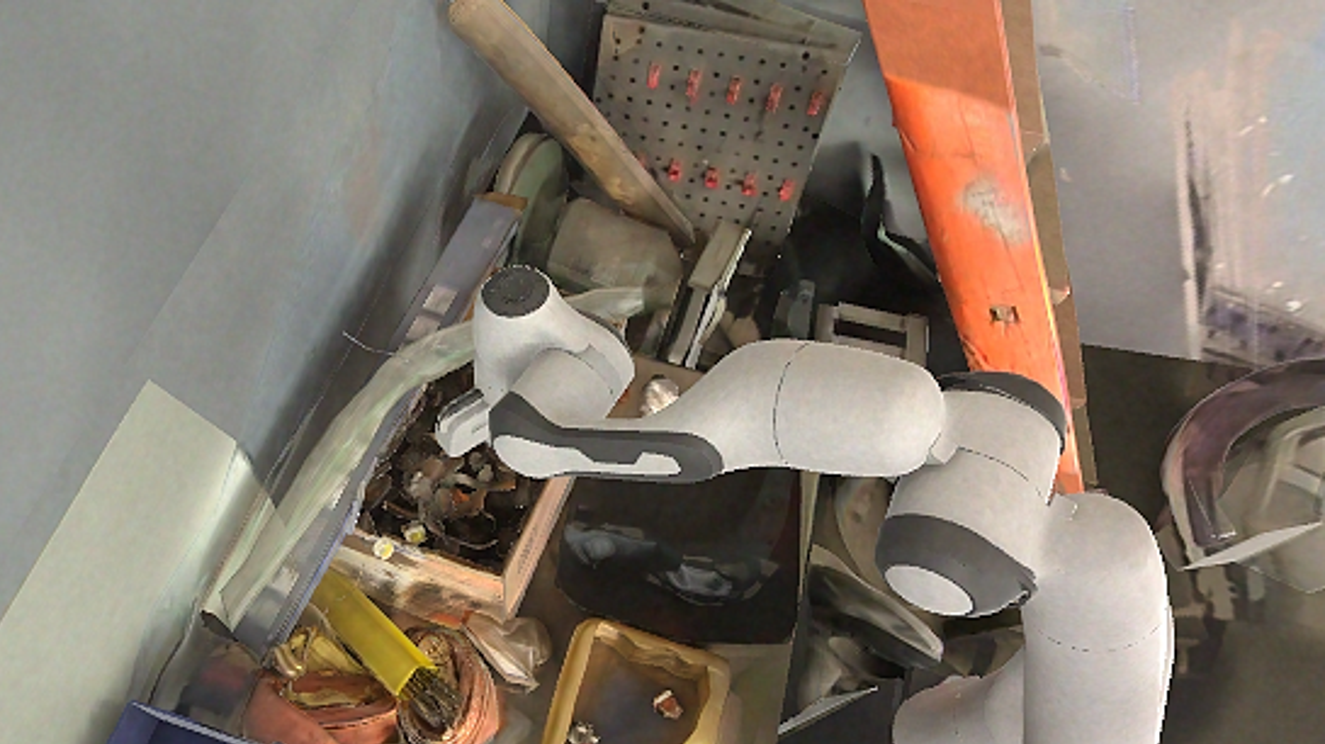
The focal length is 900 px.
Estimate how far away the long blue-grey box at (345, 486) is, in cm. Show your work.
True span ≈ 33.0 cm
Endpoints: (249, 649), (399, 398)
Apparent span = sqrt((399 - 249)^2 + (649 - 398)^2) = 292 px
Depth = focal length * true span / apparent span = 900 * 33.0 / 292 = 101.7 cm
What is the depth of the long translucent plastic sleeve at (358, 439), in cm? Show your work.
True span ≈ 41.8 cm
Endpoints: (221, 594), (463, 321)
Apparent span = sqrt((463 - 221)^2 + (594 - 321)^2) = 365 px
Depth = focal length * true span / apparent span = 900 * 41.8 / 365 = 103.1 cm
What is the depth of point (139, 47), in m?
0.621
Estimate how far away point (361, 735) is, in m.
1.014
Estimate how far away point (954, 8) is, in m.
0.970
